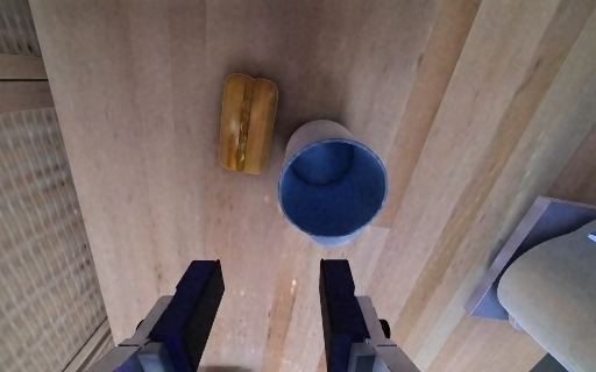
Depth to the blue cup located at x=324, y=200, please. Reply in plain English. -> The blue cup located at x=324, y=200 sits about 9.3 inches away.
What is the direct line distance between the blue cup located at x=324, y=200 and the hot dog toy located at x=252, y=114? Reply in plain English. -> Close to 4.3 inches.
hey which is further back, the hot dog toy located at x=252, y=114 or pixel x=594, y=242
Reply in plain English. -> The more distant is pixel x=594, y=242.
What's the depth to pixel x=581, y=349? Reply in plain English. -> About 8.9 inches.
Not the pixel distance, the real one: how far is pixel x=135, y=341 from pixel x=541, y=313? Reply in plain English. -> Best guess: 15.4 inches.
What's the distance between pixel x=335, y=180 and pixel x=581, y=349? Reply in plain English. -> Roughly 11.5 inches.
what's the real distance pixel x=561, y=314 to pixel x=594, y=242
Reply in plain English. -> That's roughly 3.5 inches.
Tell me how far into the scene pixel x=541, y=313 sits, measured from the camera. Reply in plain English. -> Approximately 10.3 inches.
